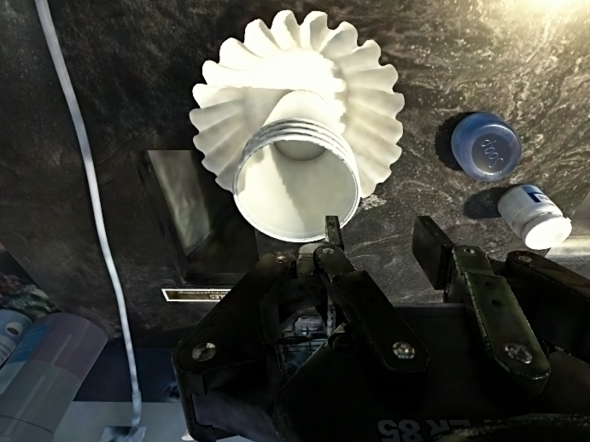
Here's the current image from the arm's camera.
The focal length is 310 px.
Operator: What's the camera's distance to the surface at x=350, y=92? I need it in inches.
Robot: 11.7
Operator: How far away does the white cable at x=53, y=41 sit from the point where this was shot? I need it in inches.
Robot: 10.4
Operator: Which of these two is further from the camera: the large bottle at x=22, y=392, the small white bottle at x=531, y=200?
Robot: large bottle
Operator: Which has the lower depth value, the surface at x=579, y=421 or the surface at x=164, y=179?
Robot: surface at x=579, y=421
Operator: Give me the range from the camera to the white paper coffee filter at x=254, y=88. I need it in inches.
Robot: 11.9
